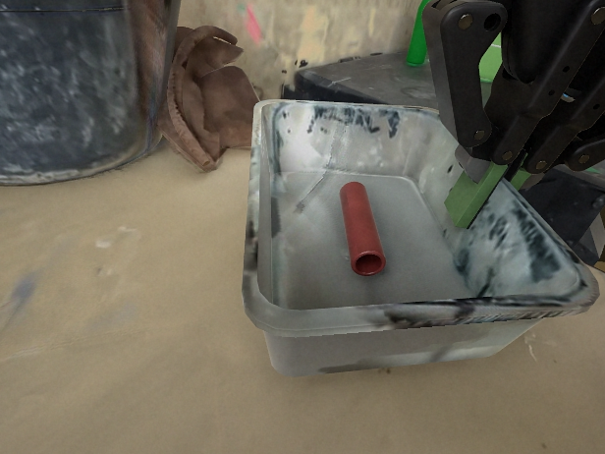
Need the closer of the brown rag near [209, 105] and the red tube near [364, 225] to the camera.
(A) the red tube (B) the brown rag
A
I need to know which is nearer the camera, the surface at [545, 17] or the surface at [185, 140].
(A) the surface at [545, 17] (B) the surface at [185, 140]
A
Let me know the depth of the surface at [572, 288].
(A) 4.8 in (B) 10.5 in
A
Give me the direct distance from the surface at [470, 311] to the red tube near [364, 225].
(A) 15.9 in (B) 3.4 in (C) 7.3 in
B
Could you estimate how much farther the surface at [94, 87] is from the camera than the surface at [469, 332]?
(A) 2.0 in (B) 3.1 in (C) 4.9 in (D) 7.7 in
C
What's the distance to the surface at [477, 120] from the camera position?
(A) 3.3 in (B) 6.1 in
B
Is the surface at [470, 311] more distant from the camera than 8 in?
(A) No (B) Yes
A
I want to know how far the brown rag near [209, 105] is from the surface at [545, 17].
(A) 11.7 in (B) 25.1 in
A
